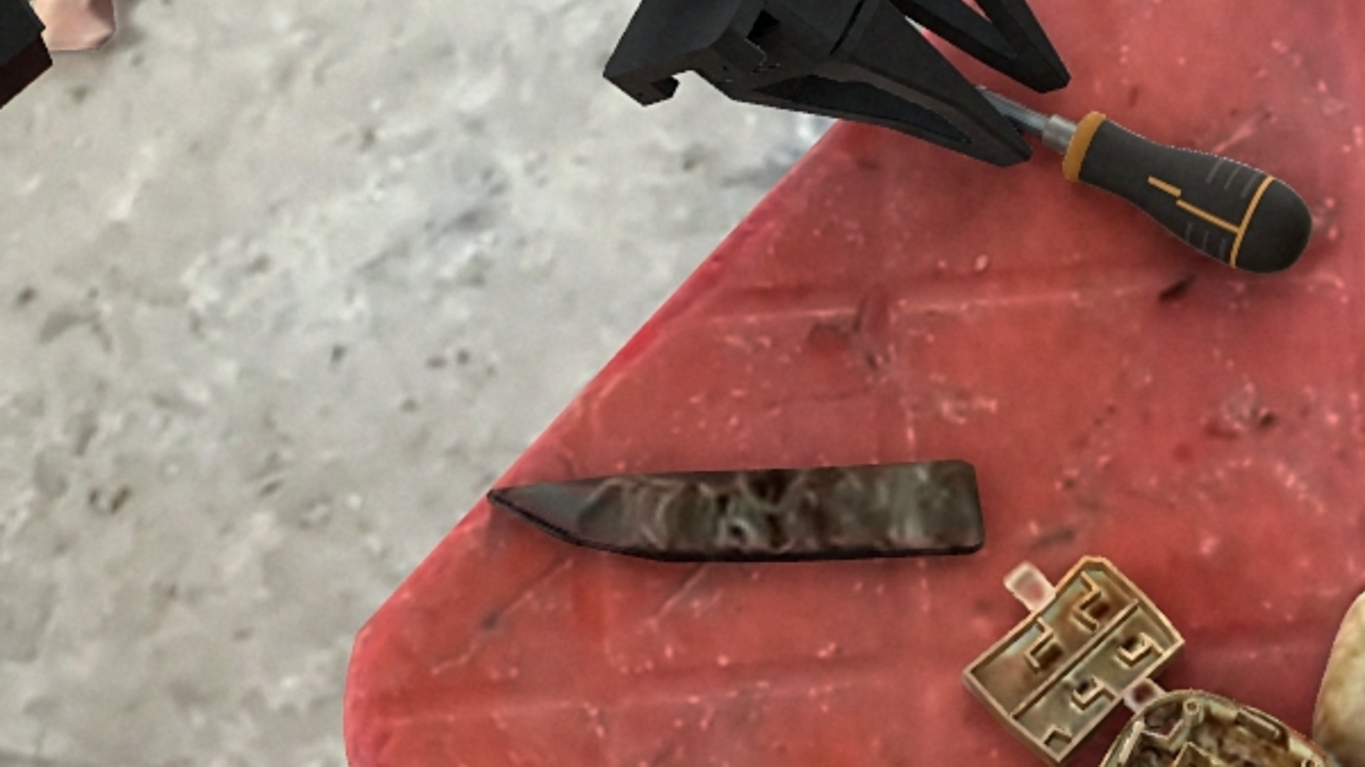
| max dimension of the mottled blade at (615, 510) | 0.4 feet. |
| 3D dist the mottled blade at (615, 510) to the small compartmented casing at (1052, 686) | 0.4 feet. |
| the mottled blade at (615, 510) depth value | 5.3 feet. |
